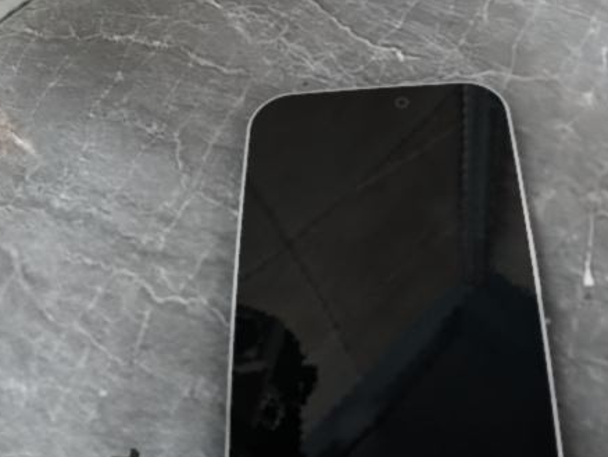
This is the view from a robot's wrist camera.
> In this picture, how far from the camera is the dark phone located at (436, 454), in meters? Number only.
0.128
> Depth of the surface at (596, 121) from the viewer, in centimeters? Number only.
17.6
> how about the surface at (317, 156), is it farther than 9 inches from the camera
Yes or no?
No.
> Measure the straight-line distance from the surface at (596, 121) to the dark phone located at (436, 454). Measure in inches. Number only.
4.3
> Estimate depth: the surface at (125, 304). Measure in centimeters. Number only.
16.5
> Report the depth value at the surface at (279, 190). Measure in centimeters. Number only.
16.6
